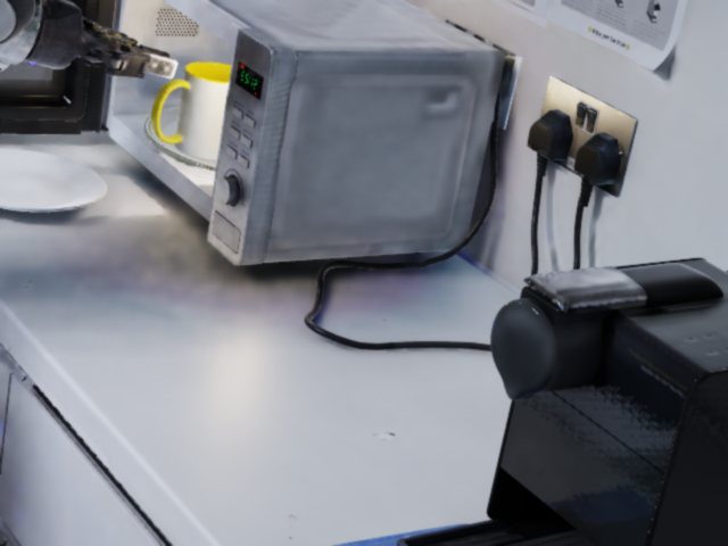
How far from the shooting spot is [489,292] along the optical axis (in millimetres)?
1880

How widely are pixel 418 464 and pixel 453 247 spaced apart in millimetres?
491

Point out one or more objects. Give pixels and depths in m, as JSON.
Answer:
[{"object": "white plate", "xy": [54, 187], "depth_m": 1.930}, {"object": "socket", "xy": [567, 92], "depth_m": 1.797}, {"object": "black power cable", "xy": [393, 345], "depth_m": 1.689}, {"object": "power plug", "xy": [559, 140], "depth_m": 1.786}, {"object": "power cord", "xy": [539, 178], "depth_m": 1.823}]

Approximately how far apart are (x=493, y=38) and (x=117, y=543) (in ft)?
2.471

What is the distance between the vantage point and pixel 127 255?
1.800 m

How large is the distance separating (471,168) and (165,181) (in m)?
0.362

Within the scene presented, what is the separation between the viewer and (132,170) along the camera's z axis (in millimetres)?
2048

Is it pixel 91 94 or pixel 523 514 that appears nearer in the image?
pixel 523 514

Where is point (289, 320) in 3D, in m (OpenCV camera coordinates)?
(-0.075, 0.048, 1.716)

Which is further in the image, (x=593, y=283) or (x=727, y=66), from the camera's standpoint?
(x=727, y=66)

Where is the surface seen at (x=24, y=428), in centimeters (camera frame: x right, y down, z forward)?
(-32.5, 14.8, 162.0)

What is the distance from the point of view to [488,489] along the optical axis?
1458 mm

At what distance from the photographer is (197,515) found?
4.379ft

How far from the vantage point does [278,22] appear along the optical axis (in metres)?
1.793

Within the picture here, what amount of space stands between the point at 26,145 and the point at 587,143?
2.356ft

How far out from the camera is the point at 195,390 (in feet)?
5.035

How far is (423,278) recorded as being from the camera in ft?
6.191

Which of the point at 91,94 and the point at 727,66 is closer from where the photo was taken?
the point at 727,66
